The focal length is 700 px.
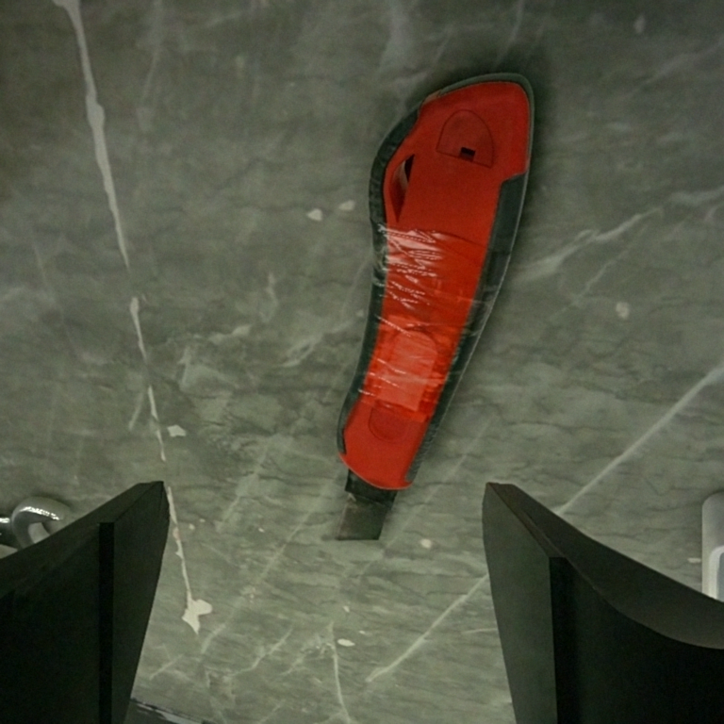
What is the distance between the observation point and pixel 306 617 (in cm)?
34.4

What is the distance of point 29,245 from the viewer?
0.820 feet

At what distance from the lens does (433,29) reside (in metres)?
0.172

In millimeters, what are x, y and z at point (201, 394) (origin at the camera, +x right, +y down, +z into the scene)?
(-62, 13, 271)

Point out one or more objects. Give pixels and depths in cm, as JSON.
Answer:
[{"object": "red utility knife", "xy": [438, 325], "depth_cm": 20.1}]

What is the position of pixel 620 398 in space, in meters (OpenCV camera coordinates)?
(0.081, 0.011, 0.220)

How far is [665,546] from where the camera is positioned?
0.824 ft

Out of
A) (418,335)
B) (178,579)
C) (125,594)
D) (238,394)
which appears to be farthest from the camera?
(178,579)

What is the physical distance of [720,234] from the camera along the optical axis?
182mm

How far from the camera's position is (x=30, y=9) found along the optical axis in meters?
0.198

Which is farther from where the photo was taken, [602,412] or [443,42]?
[602,412]

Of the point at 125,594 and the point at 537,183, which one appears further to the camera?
the point at 537,183

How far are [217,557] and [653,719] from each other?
28.5 cm

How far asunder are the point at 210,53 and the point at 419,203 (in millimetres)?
71

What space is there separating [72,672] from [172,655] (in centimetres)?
33.0

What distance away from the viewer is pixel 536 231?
19.5cm

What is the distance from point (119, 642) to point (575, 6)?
16.3 cm

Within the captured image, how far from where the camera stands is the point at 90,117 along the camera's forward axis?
213 mm
